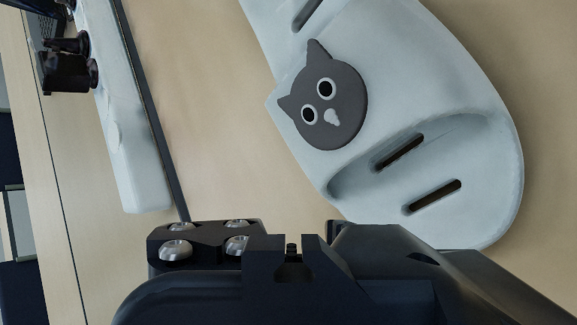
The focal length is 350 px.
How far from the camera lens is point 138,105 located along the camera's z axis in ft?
1.398

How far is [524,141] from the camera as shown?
15.5 cm

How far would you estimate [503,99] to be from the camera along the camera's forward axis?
15.9 cm

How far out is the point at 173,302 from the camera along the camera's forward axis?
4.2 cm

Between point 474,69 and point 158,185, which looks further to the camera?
point 158,185

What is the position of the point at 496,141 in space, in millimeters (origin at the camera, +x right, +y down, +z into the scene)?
(87, -9, 147)

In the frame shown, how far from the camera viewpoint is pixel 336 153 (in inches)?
6.59

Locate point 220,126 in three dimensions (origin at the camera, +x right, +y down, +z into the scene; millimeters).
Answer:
(-64, -34, 329)

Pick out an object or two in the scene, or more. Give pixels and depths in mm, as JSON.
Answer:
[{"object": "power strip", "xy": [121, 89], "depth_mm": 422}]

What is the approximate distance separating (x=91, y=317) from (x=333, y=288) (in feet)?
2.861

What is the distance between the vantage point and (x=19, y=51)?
1107 millimetres

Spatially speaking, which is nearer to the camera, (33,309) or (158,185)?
(158,185)

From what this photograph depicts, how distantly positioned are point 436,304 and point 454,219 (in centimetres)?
14.1

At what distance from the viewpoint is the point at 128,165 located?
1.267 feet

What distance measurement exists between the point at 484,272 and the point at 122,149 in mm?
398

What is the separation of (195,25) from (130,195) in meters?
0.192

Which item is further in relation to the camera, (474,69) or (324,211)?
(324,211)

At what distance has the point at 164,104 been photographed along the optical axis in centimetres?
40.9
